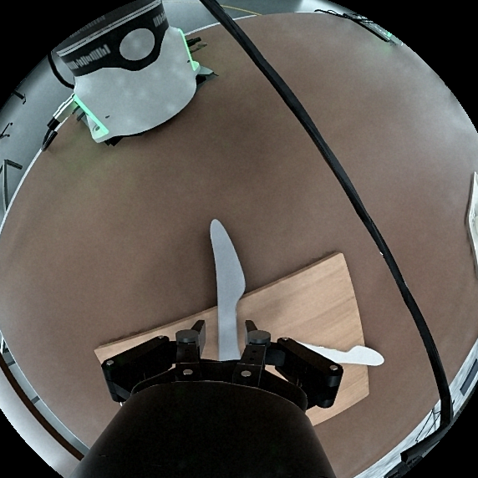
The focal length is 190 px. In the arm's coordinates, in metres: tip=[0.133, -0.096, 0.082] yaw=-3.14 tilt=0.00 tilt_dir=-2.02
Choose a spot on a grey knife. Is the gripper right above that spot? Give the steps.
Grey knife: pixel (227, 292)
Going straight down, the gripper lands at: (225, 328)
Error right in the image ≈ 0.003 m
Error up in the image ≈ 0.038 m
Image right, in the arm's axes = (cos(yaw), sin(yaw)) = (cos(-3.14), sin(-3.14)) = (-1.000, -0.002)
Image up, in the arm's axes = (-sin(yaw), cos(yaw)) = (0.002, -1.000)
Move = error right × image right + error up × image up = 0.003 × (-1.000, -0.002) + 0.038 × (0.002, -1.000) = (-0.003, -0.038) m
Goal = tip + move = (0.133, -0.096) + (-0.003, -0.038) = (0.130, -0.134) m
Distance to move = √((-0.003)² + (-0.038)²) = 0.038 m
Lined up (within 0.02 m)? 0.038 ≥ 0.02, so no
